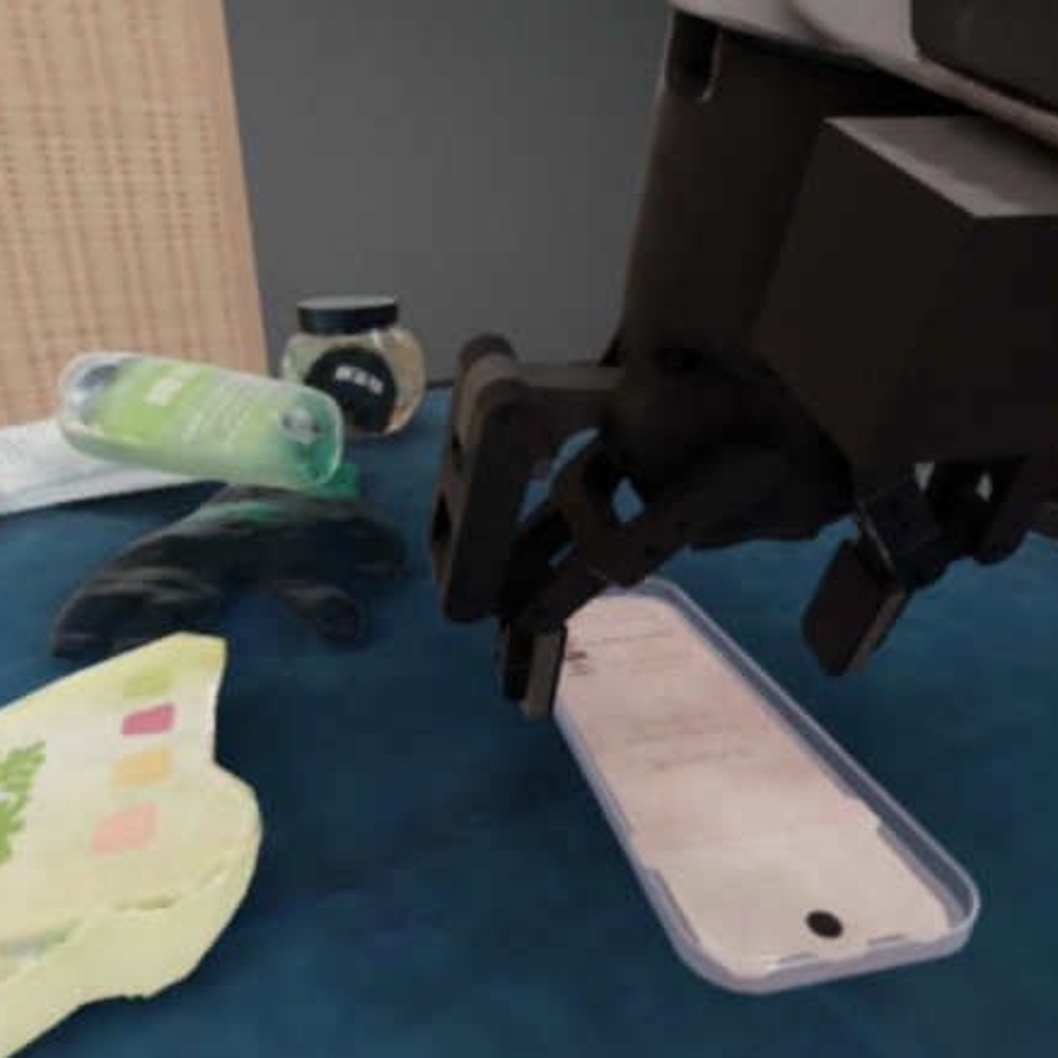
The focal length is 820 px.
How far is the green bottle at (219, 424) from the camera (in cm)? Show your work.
True size ≈ 13.9 cm
Opposite edges: (56, 397), (342, 445)
Apparent size = √((342 − 56)² + (445 − 397)²) = 290 px
Depth = focal length × true size / apparent size = 820 × 13.9 / 290 = 39.3 cm
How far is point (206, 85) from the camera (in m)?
0.964
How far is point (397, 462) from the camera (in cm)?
50.6
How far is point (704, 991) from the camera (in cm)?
16.8
